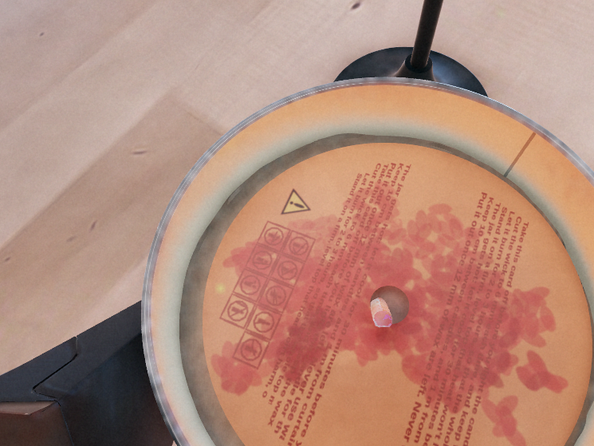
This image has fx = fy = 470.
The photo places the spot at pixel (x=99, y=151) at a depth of 7.8in.
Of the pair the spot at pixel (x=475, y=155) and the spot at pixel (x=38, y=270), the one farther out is the spot at pixel (x=38, y=270).
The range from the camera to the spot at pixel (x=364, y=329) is 3.3in.
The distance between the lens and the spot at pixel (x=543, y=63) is 7.9in.
